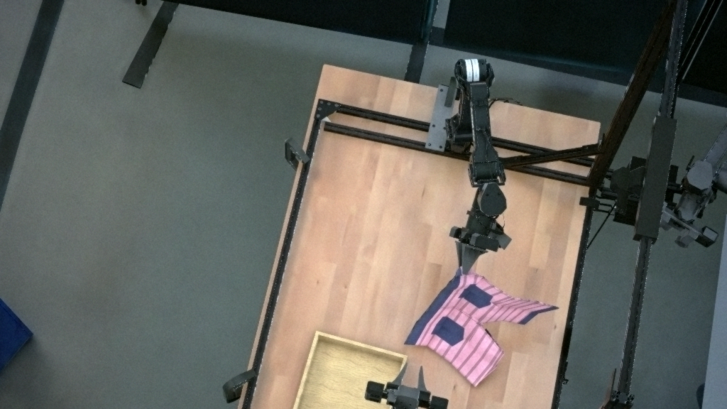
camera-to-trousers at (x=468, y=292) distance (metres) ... 3.9
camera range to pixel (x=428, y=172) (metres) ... 4.2
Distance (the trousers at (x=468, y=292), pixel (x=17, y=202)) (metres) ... 1.8
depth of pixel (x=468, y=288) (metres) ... 3.8
